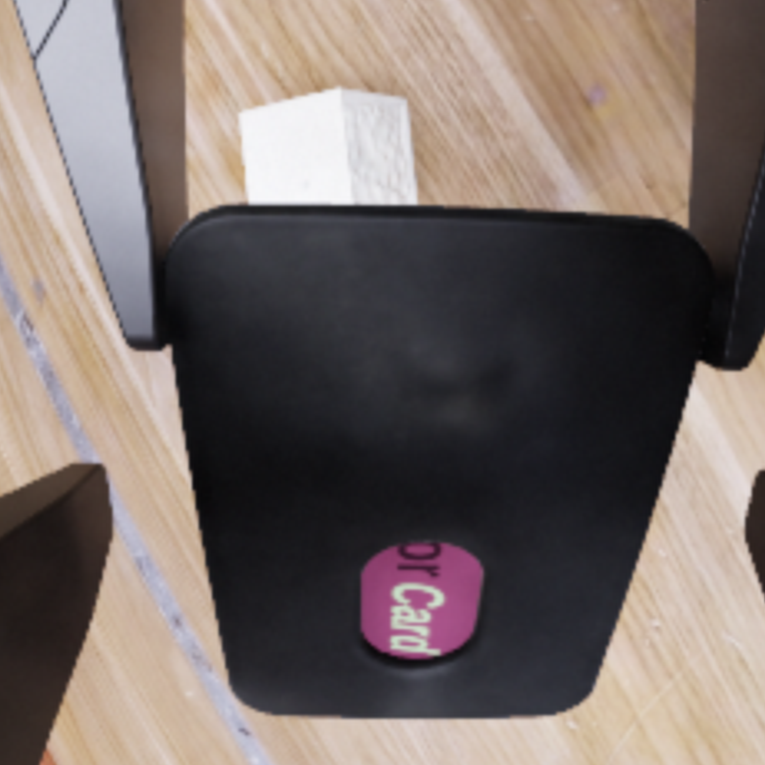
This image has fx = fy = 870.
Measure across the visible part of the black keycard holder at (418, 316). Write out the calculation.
Real span: about 6.4 cm
Opposite edges: (188, 460), (668, 460)
Span in pixels = 668 - 188 = 480 px
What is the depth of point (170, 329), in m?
0.099
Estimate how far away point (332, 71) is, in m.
0.382
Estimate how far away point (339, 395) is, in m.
0.105
